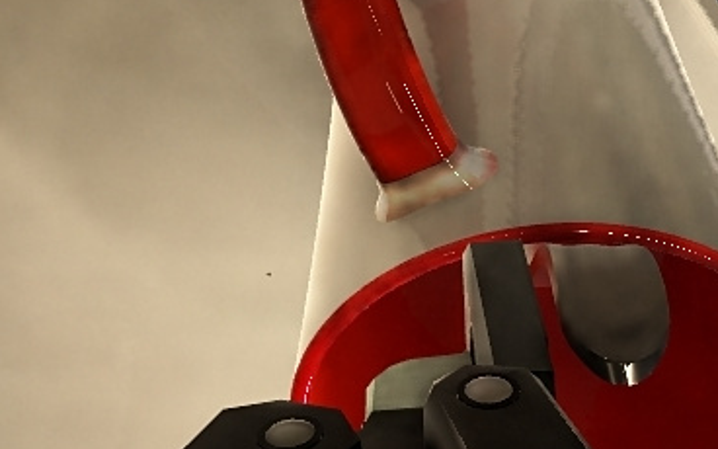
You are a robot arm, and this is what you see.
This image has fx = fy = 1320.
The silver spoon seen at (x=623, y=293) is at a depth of 161 mm.
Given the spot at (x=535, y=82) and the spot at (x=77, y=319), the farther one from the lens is the spot at (x=77, y=319).
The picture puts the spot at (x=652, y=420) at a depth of 265 mm.
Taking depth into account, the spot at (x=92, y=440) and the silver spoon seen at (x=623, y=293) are 276 mm apart.
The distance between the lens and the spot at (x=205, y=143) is 328 mm.
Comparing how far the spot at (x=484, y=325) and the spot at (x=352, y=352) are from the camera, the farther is the spot at (x=352, y=352).
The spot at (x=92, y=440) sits 406 mm from the camera.
